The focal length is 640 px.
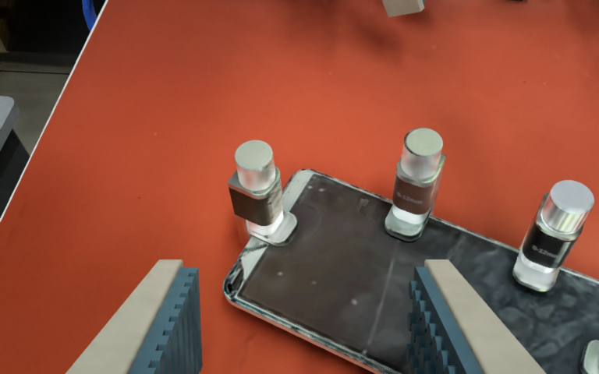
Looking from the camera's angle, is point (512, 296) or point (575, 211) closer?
point (575, 211)

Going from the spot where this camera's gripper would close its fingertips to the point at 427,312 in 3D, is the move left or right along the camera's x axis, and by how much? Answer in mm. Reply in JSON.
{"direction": "right", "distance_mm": 19}

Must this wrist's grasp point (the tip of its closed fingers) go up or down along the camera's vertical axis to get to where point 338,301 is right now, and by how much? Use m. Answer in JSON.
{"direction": "down", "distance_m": 0.024}

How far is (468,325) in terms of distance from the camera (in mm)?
87

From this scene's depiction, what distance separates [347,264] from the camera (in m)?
0.271

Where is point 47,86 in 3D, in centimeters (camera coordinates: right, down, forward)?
(-57.8, -23.2, 146.8)

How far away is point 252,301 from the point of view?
0.863 feet

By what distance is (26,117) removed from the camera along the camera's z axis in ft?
4.637

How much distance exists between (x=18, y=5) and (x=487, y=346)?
1.547 meters

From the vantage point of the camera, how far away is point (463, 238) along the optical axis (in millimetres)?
276

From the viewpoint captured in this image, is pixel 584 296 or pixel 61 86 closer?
pixel 584 296

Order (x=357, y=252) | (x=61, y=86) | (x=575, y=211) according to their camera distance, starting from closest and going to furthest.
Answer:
(x=575, y=211)
(x=357, y=252)
(x=61, y=86)

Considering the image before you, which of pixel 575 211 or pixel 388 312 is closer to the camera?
pixel 575 211

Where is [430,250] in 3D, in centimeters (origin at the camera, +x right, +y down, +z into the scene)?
(5.6, 2.7, 27.3)

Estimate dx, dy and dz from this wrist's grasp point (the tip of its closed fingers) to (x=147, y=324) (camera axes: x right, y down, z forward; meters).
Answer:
(-0.022, -0.004, -0.026)

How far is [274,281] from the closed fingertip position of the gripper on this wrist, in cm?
15.6

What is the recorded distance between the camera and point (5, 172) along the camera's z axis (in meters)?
0.455

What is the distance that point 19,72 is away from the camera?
4.914ft

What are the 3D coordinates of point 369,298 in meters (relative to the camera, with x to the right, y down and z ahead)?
(0.029, 0.046, 0.262)

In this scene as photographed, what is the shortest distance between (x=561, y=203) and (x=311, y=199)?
10.9cm

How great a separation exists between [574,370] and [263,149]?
14.4 centimetres

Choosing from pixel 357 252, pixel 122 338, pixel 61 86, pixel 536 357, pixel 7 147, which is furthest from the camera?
pixel 61 86

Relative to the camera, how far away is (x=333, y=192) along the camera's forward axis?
0.964 ft

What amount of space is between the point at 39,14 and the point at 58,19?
5.1 cm

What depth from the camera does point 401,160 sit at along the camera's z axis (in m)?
0.254

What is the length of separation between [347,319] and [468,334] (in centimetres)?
17.5
